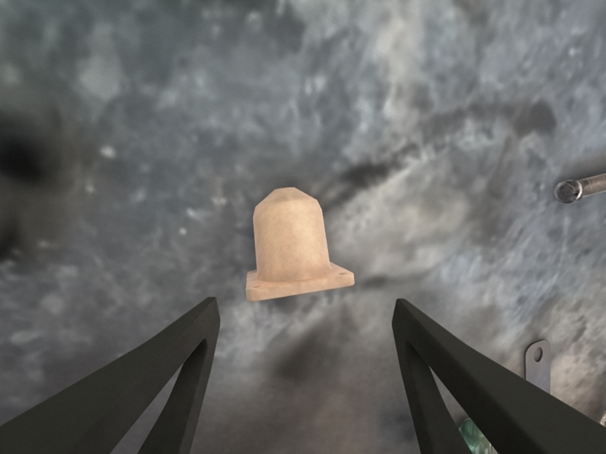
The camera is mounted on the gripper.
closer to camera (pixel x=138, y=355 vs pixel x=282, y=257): pixel x=138, y=355
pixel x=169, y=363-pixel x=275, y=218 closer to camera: pixel x=169, y=363
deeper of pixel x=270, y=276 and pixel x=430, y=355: pixel x=270, y=276
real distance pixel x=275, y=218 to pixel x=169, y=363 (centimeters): 5.9
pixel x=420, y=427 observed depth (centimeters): 8.5
